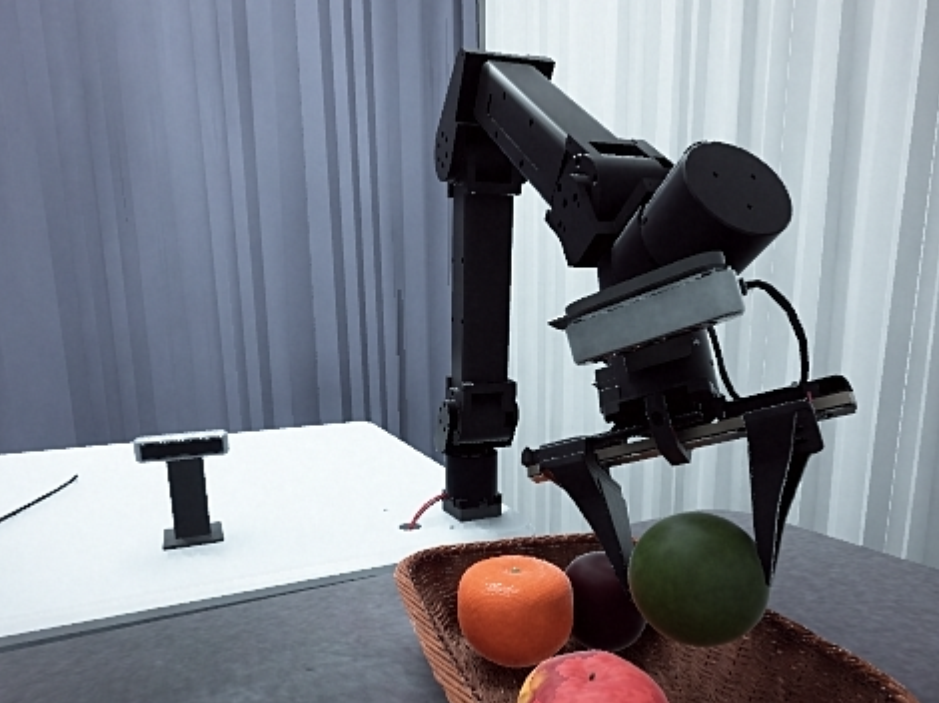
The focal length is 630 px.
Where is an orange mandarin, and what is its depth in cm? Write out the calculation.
Pixel: (514, 620)
Endpoints: (457, 611), (572, 611)
Size in pixels = 572 − 457 = 115 px
Physical size ≈ 7.4 cm
Depth = focal length × physical size ÷ size in pixels = 630 × 7.4 ÷ 115 = 40.5 cm
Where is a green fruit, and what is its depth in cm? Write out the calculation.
Pixel: (688, 586)
Endpoints: (673, 513), (719, 644)
Size in pixels = √((719 − 673)² + (644 − 513)²) = 139 px
Physical size ≈ 6.4 cm
Depth = focal length × physical size ÷ size in pixels = 630 × 6.4 ÷ 139 = 29.0 cm
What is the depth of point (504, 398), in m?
0.66
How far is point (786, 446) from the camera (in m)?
0.29
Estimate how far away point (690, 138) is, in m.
1.68
